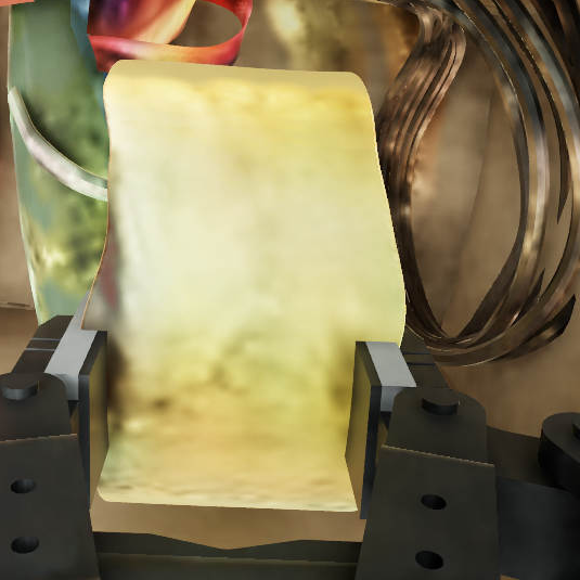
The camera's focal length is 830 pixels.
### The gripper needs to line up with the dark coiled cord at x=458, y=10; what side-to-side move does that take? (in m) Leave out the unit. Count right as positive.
0.058

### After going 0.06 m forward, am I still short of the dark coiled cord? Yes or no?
yes

